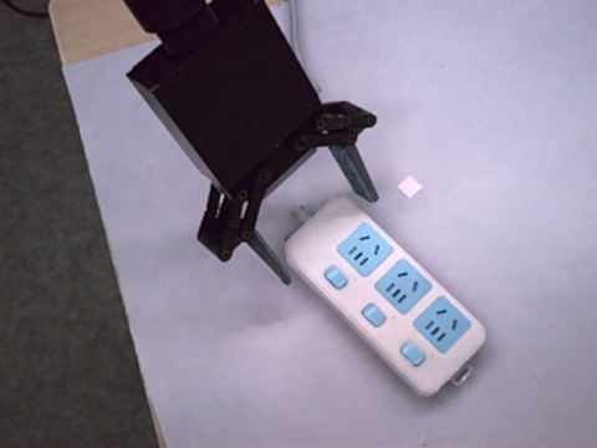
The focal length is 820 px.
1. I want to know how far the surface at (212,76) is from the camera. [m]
It's 0.52 meters away.
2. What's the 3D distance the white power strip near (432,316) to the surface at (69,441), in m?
Straight line: 0.84 meters.
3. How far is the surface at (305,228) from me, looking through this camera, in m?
It's roughly 0.66 meters from the lens.
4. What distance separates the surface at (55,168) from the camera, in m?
1.43 meters.
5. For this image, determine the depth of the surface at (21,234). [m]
Close to 1.39 meters.
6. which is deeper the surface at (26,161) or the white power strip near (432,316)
Farther: the surface at (26,161)
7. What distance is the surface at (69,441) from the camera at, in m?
1.28 meters.
